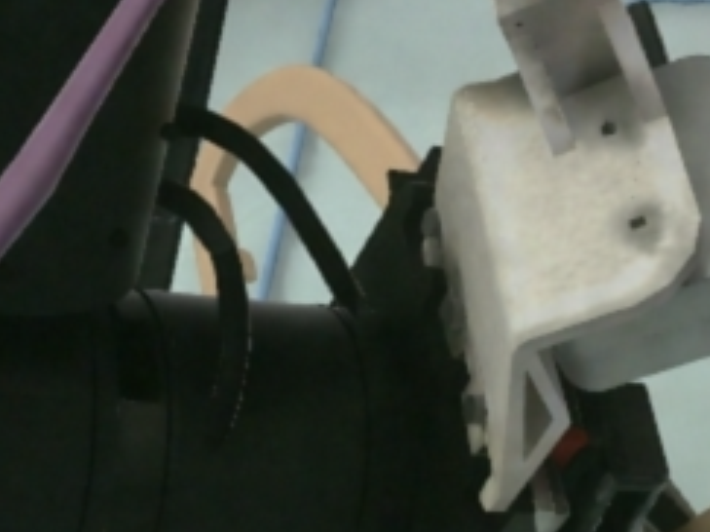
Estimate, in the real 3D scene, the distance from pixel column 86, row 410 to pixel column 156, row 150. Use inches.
approximately 1.8 inches

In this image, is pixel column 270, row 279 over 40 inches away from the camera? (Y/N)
N

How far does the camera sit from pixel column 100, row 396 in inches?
approximately 14.7 inches

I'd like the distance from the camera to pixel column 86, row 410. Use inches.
approximately 14.6 inches

